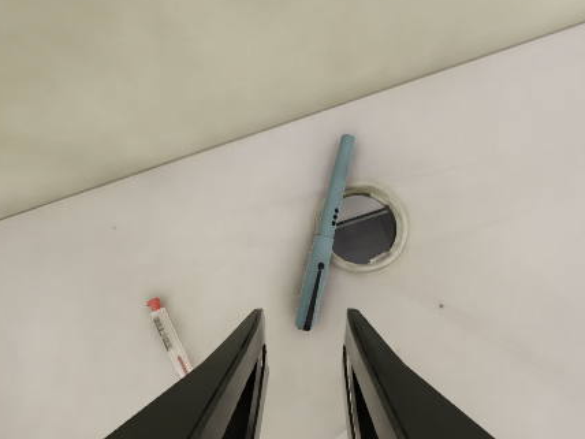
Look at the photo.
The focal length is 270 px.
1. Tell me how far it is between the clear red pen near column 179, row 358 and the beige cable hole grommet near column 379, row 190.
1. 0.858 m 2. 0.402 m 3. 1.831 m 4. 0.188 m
4
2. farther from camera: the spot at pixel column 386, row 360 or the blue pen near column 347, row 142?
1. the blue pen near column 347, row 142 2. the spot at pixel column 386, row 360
1
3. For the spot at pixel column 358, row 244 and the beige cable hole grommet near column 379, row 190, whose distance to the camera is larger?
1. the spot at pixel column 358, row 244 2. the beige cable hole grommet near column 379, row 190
1
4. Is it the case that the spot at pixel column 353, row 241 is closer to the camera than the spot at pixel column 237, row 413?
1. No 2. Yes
1
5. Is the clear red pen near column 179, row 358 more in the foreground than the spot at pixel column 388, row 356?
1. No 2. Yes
1
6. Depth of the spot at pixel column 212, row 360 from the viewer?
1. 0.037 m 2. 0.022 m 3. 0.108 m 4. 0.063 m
4
